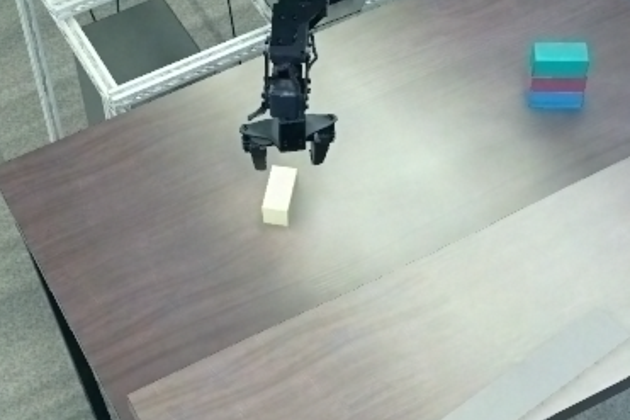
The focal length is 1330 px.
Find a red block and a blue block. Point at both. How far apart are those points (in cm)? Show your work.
Red block: pixel (562, 87), depth ≈ 150.9 cm
Blue block: pixel (571, 97), depth ≈ 152.3 cm
Difference across the image ≈ 1.7 cm
Depth difference = 152.3 - 150.9 = 1.4 cm
Straight-line distance = sqrt(difference across the image^2 + depth difference^2) = sqrt(1.7^2 + 1.4^2) = 2.2 cm
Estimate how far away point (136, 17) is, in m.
2.033
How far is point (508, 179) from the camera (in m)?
1.481
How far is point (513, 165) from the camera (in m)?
1.492
